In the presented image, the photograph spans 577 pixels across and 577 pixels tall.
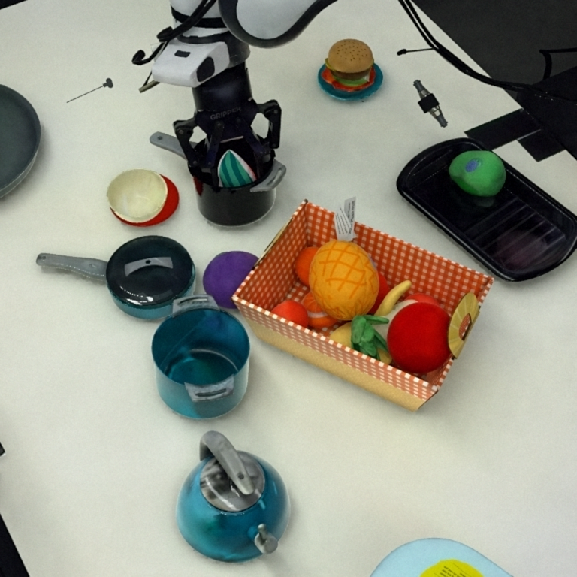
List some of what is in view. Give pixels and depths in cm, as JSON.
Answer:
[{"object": "orange plush toy", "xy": [339, 279], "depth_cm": 126.8}, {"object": "green plush toy", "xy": [474, 167], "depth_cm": 146.2}, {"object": "watermelon plush toy", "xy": [227, 174], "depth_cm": 138.7}, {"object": "teal kettle", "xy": [224, 532], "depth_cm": 114.6}, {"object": "red plush toy", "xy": [409, 333], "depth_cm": 122.6}, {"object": "teal pot", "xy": [193, 380], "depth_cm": 132.1}]

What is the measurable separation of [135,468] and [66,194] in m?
0.44

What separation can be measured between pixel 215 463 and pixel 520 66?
193.1cm

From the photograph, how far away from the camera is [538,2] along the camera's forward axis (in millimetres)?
2964

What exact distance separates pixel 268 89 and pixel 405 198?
30.8 cm

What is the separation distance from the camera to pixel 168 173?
1.53 meters

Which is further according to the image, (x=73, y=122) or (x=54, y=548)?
(x=73, y=122)

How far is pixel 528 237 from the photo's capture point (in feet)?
4.79

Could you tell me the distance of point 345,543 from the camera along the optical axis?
1.20 m

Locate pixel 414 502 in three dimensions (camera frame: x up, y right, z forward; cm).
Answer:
(-24.2, 14.2, 122.6)

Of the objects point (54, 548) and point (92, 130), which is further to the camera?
point (92, 130)

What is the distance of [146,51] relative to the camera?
1.69 m

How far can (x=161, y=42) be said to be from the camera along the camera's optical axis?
131.6 centimetres

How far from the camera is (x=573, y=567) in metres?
1.18

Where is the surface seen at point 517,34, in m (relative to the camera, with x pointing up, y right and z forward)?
(0.674, 0.608, 2.882)

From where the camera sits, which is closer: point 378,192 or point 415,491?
point 415,491

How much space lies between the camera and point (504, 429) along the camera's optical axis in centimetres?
128.4

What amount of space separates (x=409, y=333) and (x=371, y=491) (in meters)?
0.18
